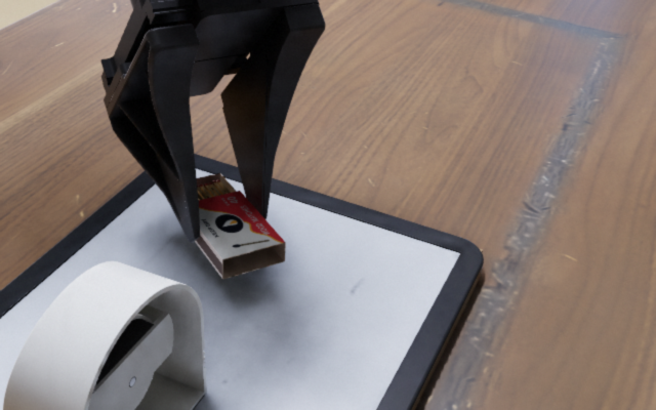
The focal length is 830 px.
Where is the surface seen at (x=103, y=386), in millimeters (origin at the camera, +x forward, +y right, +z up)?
(308, -83, -67)

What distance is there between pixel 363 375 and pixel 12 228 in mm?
231

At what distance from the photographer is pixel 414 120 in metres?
0.61

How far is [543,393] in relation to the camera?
0.41 m

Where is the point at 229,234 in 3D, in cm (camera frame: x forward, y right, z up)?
(42.7, -5.1, -1.5)

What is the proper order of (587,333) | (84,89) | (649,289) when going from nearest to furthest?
(587,333)
(649,289)
(84,89)

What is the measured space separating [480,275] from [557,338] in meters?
0.06

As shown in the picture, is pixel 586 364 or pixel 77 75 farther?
pixel 77 75

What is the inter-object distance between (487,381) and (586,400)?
0.05 meters

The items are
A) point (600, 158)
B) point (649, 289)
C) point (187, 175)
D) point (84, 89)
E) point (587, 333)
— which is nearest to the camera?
point (187, 175)

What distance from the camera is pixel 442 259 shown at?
18.40 inches

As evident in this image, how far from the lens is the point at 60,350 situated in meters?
0.29

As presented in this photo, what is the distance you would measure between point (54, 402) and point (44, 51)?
443 millimetres

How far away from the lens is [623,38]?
2.452 feet

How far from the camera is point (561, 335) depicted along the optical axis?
438 millimetres

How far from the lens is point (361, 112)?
24.26 inches

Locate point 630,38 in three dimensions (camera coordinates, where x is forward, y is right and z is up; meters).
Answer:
(0.748, 0.272, 0.150)

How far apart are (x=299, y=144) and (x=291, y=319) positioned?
183 millimetres

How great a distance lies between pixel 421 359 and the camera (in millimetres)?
404

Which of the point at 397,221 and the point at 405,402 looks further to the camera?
the point at 397,221

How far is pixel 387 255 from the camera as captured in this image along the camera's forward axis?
46.8 cm

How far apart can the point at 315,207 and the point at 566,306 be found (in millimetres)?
155

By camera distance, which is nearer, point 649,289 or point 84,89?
point 649,289
